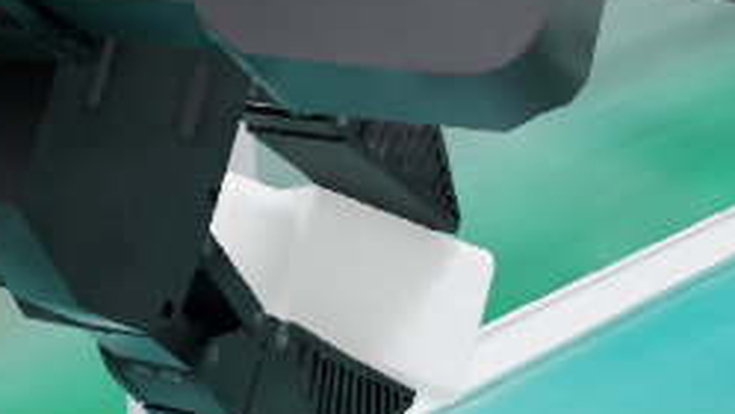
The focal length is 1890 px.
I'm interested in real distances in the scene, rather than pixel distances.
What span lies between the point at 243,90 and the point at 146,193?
33mm

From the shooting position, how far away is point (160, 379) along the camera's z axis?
0.37 metres

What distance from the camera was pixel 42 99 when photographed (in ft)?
0.92

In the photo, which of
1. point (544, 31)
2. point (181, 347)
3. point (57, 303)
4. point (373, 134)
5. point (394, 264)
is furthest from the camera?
point (394, 264)

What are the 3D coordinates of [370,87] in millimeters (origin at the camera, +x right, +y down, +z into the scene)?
(0, -15, 242)

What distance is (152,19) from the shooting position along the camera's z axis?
25.5 centimetres

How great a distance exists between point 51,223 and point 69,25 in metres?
0.03

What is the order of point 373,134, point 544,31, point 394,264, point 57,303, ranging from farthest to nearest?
point 394,264, point 373,134, point 57,303, point 544,31

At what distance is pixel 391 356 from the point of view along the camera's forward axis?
0.44 m

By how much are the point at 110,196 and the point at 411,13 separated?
0.08 metres

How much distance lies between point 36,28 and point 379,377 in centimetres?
18.1

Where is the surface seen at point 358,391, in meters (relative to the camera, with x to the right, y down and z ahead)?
(-0.002, 0.041, 0.419)

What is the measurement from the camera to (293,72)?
24.3cm

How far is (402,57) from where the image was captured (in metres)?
0.23

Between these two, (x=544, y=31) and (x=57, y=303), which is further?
(x=57, y=303)

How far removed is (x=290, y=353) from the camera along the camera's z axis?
1.272 feet

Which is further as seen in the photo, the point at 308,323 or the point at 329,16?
the point at 308,323

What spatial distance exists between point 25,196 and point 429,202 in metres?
0.17

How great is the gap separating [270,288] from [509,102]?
204 millimetres

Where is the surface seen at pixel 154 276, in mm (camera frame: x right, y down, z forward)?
(-35, 11, 311)

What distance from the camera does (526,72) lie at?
0.23 metres

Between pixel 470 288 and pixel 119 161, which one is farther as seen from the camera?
pixel 470 288

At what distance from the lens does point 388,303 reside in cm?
44.4
